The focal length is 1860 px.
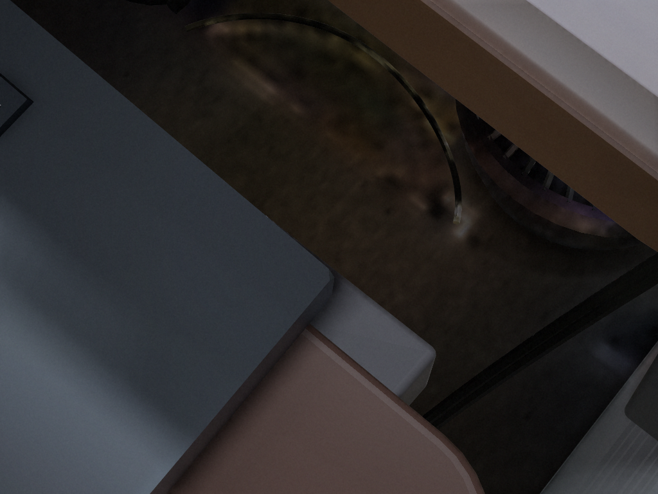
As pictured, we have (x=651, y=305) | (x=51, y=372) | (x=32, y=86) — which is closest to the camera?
(x=51, y=372)

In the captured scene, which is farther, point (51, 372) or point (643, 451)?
point (643, 451)

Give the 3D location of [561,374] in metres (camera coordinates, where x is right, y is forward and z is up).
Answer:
(0.159, 1.268, -0.087)

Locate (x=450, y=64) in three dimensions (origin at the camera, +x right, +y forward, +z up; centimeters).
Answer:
(2.3, 34.7, 3.4)

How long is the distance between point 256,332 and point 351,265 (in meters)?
0.874

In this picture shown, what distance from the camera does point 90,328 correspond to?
417 millimetres

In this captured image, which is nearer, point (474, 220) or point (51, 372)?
point (51, 372)

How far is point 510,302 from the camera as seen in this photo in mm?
1288

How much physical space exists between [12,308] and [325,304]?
7.3 centimetres

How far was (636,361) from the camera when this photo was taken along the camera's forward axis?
127.6 cm

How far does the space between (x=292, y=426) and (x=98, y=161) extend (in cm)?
7.7

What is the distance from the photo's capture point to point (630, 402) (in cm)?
117.9

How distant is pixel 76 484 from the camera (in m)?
0.401

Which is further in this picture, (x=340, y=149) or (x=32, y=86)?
(x=340, y=149)

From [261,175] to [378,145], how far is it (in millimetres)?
88

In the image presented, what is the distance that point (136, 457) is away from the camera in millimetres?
405

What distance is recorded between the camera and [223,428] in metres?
0.424

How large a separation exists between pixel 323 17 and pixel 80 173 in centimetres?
95.5

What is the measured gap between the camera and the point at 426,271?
1294 millimetres

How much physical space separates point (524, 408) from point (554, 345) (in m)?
0.617

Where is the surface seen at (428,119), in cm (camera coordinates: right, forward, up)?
(7.2, 133.8, 9.2)

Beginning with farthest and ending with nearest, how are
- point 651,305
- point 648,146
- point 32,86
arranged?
point 651,305
point 32,86
point 648,146

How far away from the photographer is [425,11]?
13.35 inches
